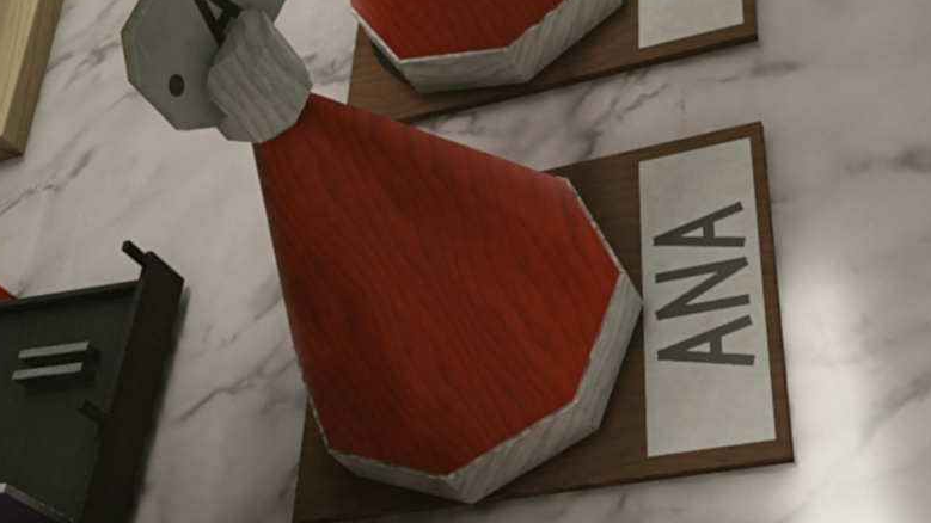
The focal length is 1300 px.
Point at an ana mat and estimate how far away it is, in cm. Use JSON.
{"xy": [700, 247], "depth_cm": 39.5}
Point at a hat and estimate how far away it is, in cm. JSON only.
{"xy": [427, 351], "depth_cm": 35.0}
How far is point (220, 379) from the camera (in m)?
0.456
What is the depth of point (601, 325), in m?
0.373
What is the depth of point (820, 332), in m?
0.369
